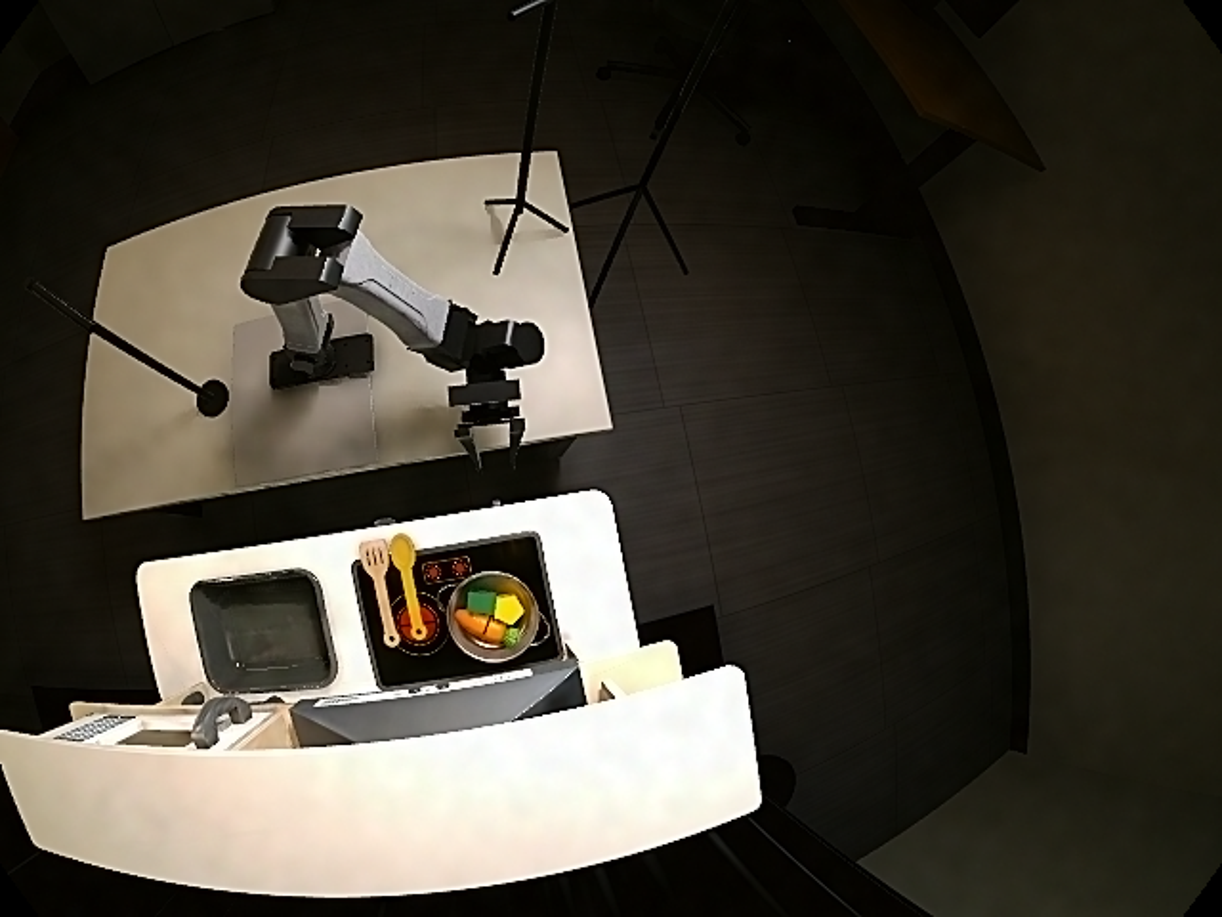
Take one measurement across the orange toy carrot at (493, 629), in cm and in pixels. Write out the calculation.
True size ≈ 8.9 cm
Endpoints: (454, 615), (517, 638)
Apparent size = √((517 - 454)² + (638 - 615)²) = 67 px
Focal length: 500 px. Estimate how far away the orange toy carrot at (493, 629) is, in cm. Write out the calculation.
Depth = focal length · true size / apparent size = 500 · 8.9 / 67 = 66.4 cm
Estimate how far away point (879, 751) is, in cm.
137.6
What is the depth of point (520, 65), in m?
1.491
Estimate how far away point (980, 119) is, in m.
0.999
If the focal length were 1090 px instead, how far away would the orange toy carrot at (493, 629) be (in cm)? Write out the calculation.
Depth = focal length · true size / apparent size = 1090 · 8.9 / 67 = 144.8 cm
